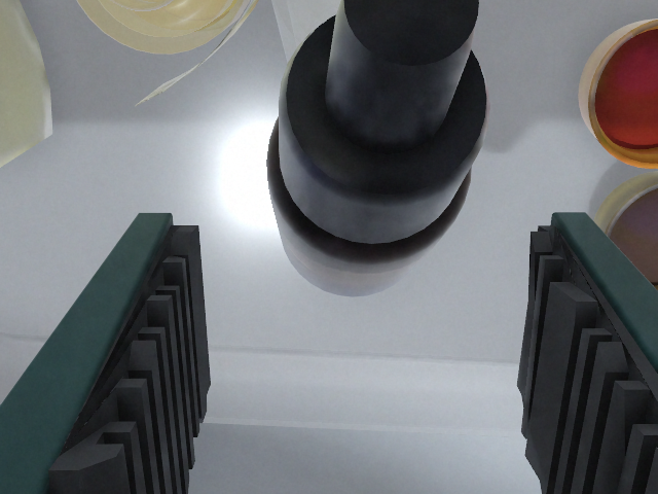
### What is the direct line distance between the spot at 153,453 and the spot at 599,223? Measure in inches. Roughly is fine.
Roughly 4 in.

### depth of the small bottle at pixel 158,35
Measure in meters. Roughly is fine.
Roughly 0.11 m.

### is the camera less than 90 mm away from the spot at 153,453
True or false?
True.

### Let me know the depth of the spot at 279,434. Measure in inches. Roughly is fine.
Roughly 7 in.

